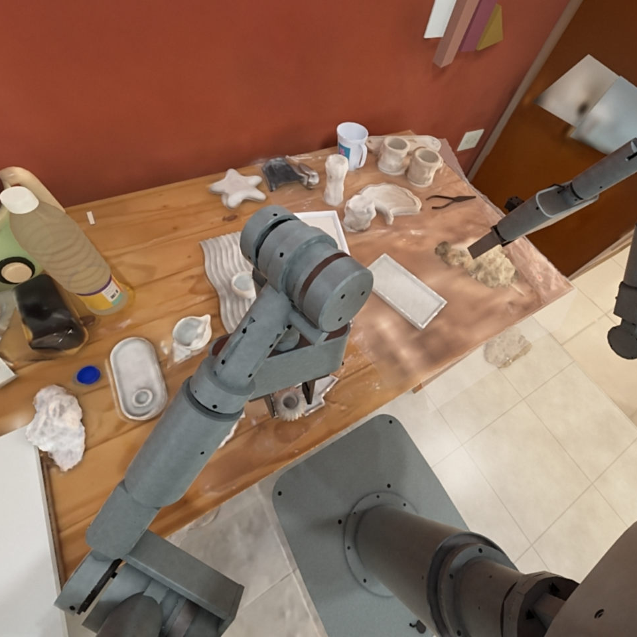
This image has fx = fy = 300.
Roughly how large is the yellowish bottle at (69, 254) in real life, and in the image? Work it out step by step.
Actual span ≈ 22.0 cm
Edges: (26, 213), (123, 306)
Span in pixels = √((123 - 26)² + (306 - 213)²) = 134 px
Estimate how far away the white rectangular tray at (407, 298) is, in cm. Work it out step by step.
Actual span ≈ 18.9 cm
Edges: (371, 264), (434, 316)
Span in pixels = √((434 - 371)² + (316 - 264)²) = 82 px
Depth = focal length · actual span / span in pixels = 300 · 18.9 / 82 = 69.1 cm
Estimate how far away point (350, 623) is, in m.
0.808
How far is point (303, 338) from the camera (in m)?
0.339
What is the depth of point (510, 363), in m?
1.617
